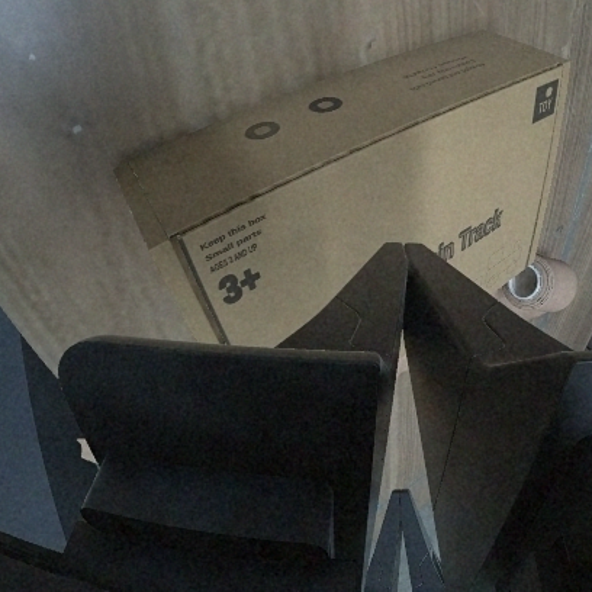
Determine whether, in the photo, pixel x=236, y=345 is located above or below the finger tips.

Pixel x=236, y=345 appears below the finger tips in the photo.

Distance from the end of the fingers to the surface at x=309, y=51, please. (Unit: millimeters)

It's 133 mm.

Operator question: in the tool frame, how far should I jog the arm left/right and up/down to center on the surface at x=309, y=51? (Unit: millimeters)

Move 34 mm left and 38 mm up.

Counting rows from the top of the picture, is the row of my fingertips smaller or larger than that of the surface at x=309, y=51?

The row number is larger for the fingertips.

